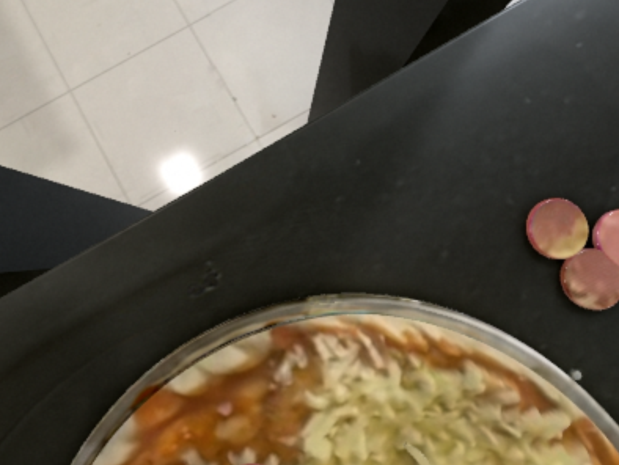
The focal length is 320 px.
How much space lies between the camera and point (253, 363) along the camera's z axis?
0.17m

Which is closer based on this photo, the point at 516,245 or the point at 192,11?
the point at 516,245

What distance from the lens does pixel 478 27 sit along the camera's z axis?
21.1 centimetres

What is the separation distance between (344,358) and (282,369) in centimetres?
3.2

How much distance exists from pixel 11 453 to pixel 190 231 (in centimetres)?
16.0

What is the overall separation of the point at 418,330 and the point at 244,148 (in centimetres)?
97.5

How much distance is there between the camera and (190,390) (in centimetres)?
16.4

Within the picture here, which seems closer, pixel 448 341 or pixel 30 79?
pixel 448 341

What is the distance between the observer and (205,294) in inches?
7.31

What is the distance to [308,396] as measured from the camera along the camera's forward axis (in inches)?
6.50

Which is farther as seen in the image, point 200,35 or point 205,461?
point 200,35

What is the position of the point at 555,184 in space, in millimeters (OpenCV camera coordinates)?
(145, -29, 210)

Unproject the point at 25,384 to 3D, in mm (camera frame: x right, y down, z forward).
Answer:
(-164, 88, 172)

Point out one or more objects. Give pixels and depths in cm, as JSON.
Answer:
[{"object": "sausage slice", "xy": [567, 231], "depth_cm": 20.4}]

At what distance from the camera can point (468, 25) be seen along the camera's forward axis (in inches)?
15.02

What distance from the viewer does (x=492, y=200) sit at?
206 mm

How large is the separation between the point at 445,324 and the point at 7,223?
417mm

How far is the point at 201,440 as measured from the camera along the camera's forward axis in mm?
164
